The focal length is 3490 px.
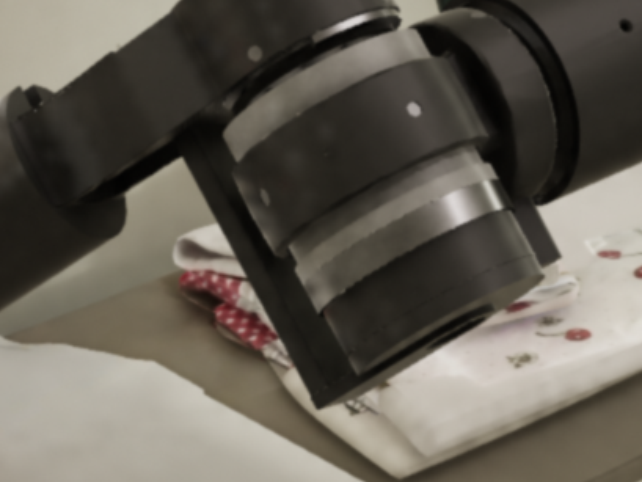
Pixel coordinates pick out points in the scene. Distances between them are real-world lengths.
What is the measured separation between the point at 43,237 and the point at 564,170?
0.24 meters

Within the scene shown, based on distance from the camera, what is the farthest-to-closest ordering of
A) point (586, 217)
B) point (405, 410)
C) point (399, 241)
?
point (586, 217), point (405, 410), point (399, 241)

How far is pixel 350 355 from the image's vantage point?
4.952 feet

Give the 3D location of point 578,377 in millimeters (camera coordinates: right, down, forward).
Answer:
(171, 91, 2312)

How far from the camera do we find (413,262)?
147.8 cm

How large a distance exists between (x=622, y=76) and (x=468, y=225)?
0.12 m

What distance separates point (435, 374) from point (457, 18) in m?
0.78

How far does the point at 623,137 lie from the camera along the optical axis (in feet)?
5.13

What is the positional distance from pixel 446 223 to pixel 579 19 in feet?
0.42

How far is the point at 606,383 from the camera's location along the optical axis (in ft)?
7.73

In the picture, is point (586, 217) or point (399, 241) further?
point (586, 217)

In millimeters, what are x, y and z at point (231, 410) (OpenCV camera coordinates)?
(-60, 114, 2347)

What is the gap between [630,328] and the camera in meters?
2.35

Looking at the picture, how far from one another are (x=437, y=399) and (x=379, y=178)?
2.660ft

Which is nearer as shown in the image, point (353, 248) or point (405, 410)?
point (353, 248)

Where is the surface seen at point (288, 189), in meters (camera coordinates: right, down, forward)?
(-0.014, -0.022, 1.491)

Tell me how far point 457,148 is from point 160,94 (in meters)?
0.14

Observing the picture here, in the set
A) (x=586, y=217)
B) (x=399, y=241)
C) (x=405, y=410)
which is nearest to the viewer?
(x=399, y=241)

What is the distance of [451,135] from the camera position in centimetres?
149.3

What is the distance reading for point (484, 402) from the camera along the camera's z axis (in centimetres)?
227.4

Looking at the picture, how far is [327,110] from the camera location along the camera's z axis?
1.48 meters

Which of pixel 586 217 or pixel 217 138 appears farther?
pixel 586 217

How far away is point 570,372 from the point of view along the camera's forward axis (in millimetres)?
2310
